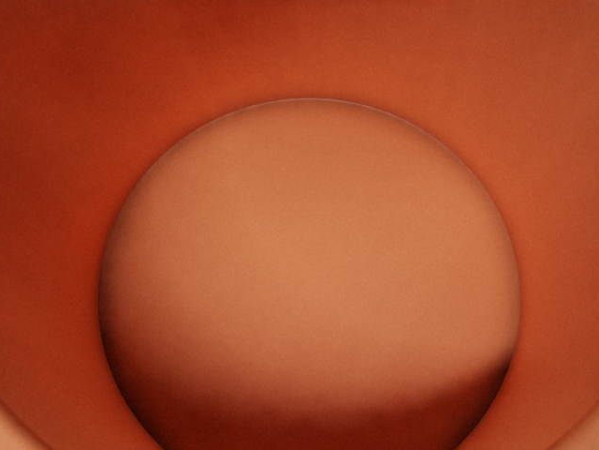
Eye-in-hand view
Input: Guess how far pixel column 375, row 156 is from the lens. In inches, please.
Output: 3.5 in
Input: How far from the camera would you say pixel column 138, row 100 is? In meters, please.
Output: 0.080 m
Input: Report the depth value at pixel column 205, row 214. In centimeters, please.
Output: 8.7 cm
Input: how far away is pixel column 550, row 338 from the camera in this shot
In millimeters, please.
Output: 69 mm
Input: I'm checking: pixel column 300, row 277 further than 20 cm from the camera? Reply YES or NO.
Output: NO
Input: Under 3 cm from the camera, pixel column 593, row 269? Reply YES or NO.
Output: NO
